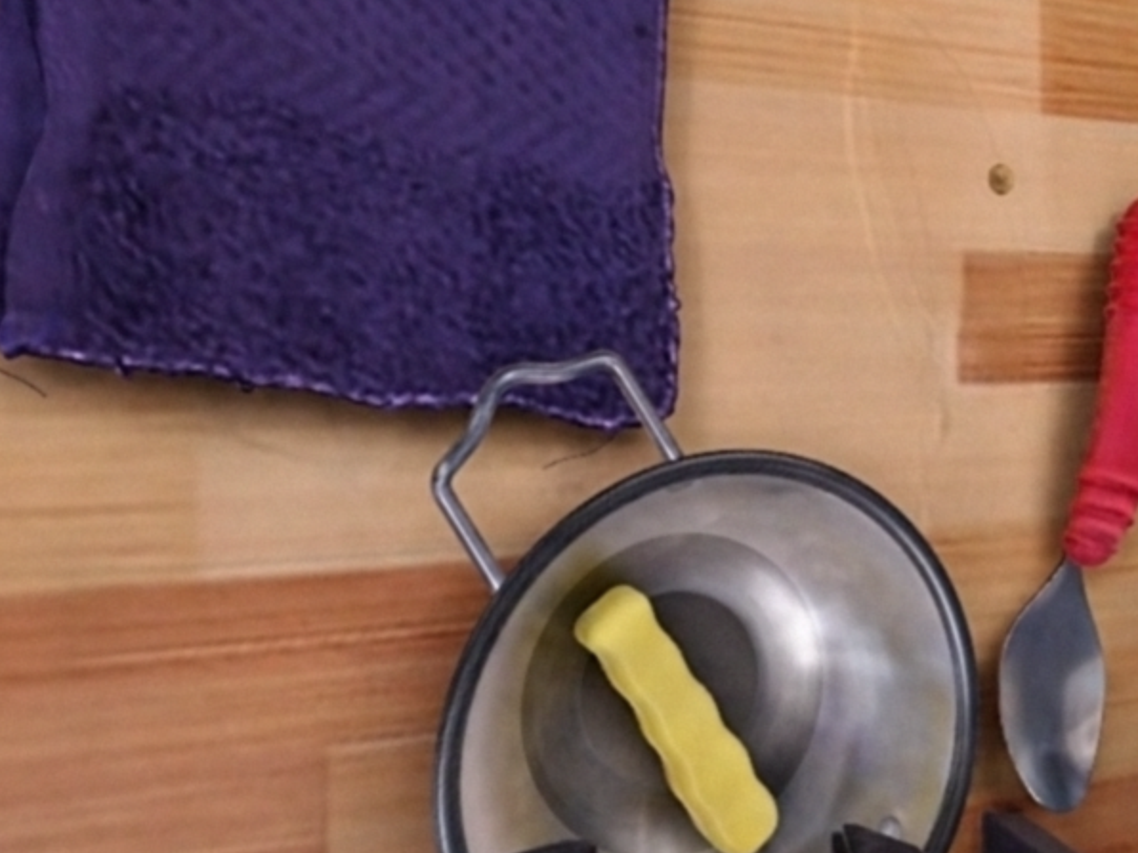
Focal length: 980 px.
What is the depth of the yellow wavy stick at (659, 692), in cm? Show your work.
Physical span ≈ 5.4 cm
Opposite edges: (599, 599), (758, 847)
Apparent span = √((758 − 599)² + (847 − 599)²) = 295 px
Distance = focal length × physical span / apparent span = 980 × 5.4 / 295 = 17.9 cm
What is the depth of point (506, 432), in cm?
17.9
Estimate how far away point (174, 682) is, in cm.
16.0
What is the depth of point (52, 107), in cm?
13.8
